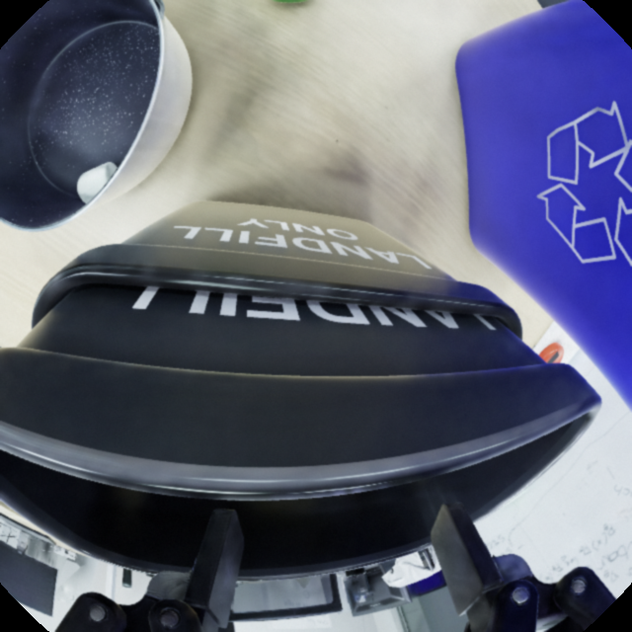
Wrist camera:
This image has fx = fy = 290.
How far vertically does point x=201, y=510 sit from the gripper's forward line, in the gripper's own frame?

29 mm down

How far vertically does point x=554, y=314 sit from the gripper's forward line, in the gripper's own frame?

56 mm up

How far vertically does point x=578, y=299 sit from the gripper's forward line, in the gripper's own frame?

71 mm up

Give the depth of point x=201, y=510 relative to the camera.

approximately 110 mm

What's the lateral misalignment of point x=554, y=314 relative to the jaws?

168 mm right

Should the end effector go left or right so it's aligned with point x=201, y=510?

left

